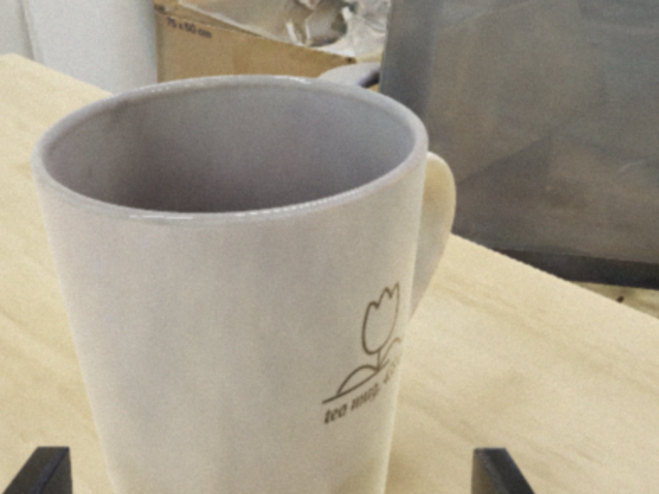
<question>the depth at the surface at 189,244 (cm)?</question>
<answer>14</answer>
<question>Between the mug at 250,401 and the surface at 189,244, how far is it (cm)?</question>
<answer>4</answer>
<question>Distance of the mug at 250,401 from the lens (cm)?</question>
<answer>16</answer>
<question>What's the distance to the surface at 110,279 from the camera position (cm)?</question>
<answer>15</answer>
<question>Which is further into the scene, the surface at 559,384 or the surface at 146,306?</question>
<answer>surface at 559,384</answer>
